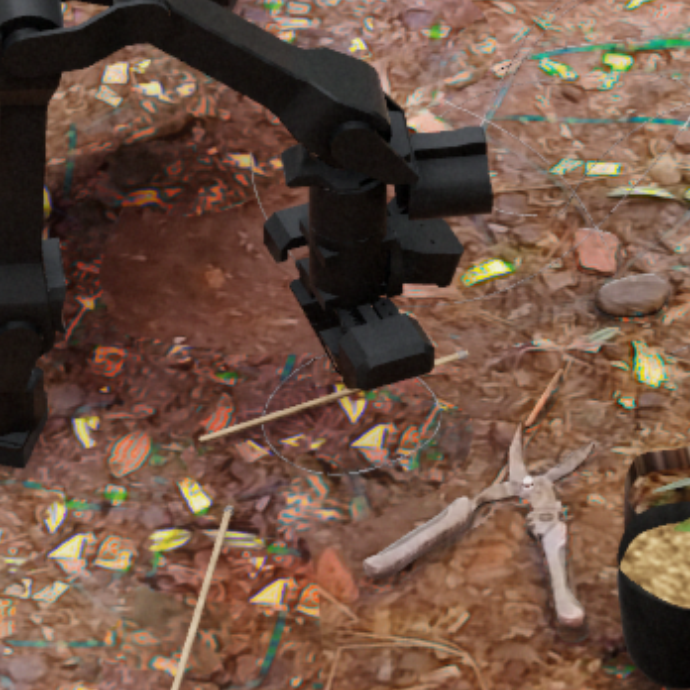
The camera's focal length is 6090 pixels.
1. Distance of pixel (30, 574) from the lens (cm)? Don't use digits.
Four hundred thirty-nine centimetres
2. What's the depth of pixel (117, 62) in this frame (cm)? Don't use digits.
Four hundred eighty-one centimetres
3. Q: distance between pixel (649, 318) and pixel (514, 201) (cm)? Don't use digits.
Seventeen centimetres
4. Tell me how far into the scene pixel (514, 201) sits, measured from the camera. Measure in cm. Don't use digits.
Four hundred sixty-eight centimetres
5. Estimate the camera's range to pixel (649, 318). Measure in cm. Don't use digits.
Four hundred fifty-eight centimetres
